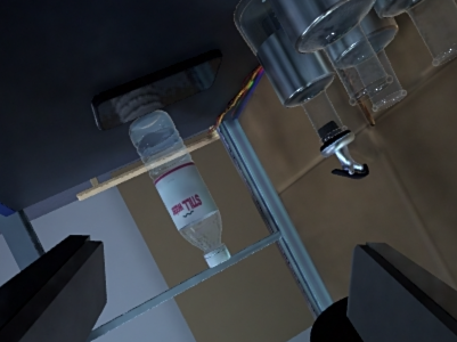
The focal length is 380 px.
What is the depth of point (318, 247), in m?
0.655
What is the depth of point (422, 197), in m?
0.389
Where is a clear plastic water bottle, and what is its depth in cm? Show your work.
Position in the image: (205, 217)
Opposite edges: (159, 192), (199, 172)
Apparent size = √((199 − 159)² + (192 − 172)²) = 45 px
Real size ≈ 5.9 cm
Depth = focal length × real size ÷ apparent size = 380 × 5.9 ÷ 45 = 49.8 cm
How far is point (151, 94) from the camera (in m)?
0.423
